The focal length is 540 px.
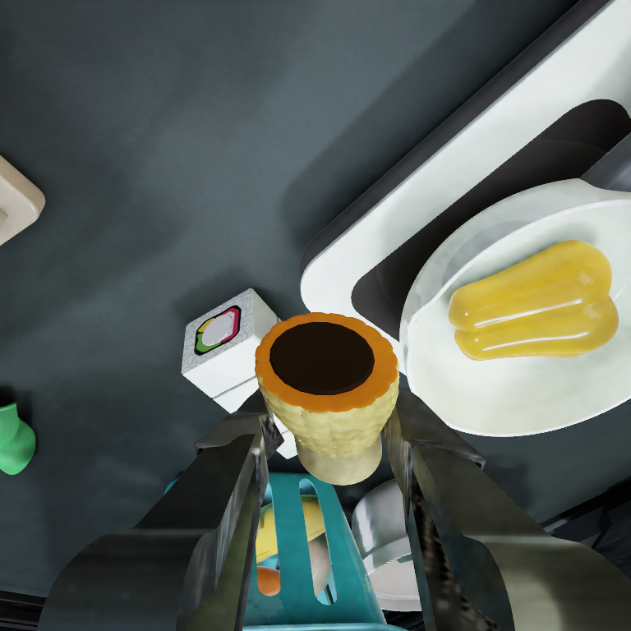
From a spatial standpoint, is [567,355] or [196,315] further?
[196,315]

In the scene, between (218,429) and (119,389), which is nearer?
(218,429)

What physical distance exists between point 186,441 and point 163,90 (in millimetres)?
211

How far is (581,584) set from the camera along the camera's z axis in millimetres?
73

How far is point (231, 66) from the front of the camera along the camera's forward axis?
0.184m

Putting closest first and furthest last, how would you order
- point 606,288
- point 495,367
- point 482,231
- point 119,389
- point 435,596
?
1. point 435,596
2. point 482,231
3. point 606,288
4. point 495,367
5. point 119,389

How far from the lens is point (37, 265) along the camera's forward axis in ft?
0.758

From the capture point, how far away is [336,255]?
0.202 m

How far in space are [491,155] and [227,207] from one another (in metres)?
0.104

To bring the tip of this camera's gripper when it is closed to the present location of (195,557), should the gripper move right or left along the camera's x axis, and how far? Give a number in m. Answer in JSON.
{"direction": "left", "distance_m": 0.022}

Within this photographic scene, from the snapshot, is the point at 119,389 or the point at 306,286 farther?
the point at 119,389

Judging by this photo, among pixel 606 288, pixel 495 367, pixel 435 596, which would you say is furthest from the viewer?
pixel 495 367

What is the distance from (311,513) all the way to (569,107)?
0.279 metres

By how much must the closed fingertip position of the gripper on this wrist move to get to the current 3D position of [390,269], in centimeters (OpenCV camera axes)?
(2.5, -4.1, 6.1)

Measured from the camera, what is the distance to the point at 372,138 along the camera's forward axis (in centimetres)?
20.7

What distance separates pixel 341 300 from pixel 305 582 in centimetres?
17.0

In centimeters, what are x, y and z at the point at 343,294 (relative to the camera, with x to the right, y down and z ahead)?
(1.1, -0.8, 21.6)

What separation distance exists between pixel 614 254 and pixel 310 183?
12.2cm

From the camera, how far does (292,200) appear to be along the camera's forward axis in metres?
0.222

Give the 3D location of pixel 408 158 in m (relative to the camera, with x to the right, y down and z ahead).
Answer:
(0.032, -0.054, 0.188)

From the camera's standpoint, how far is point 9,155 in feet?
0.647

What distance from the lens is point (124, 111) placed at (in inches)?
7.51

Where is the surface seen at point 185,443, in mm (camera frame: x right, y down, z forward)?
(-80, 78, 330)

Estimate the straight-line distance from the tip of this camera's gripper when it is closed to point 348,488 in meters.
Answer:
0.261

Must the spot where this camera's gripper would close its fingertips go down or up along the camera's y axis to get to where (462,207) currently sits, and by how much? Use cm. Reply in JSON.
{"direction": "up", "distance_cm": 6.2}

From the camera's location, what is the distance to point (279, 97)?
0.193 metres

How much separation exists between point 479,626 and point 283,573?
211 mm
